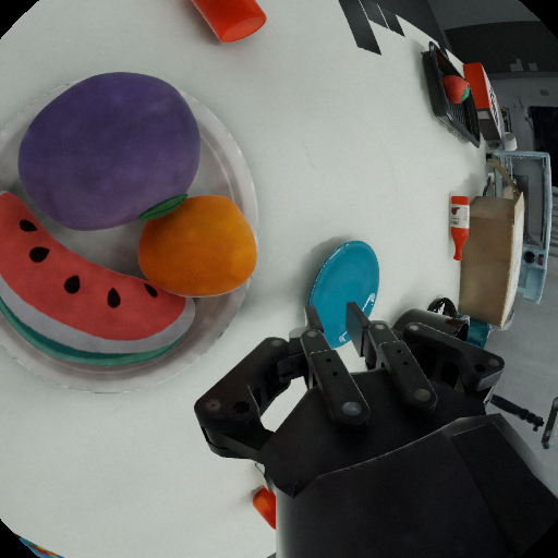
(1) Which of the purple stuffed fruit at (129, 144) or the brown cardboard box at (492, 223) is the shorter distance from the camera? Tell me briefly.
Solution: Going with the purple stuffed fruit.
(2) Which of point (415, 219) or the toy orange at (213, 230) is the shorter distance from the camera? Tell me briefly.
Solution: Going with the toy orange at (213, 230).
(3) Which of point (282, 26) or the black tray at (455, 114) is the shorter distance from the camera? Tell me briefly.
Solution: Going with point (282, 26).
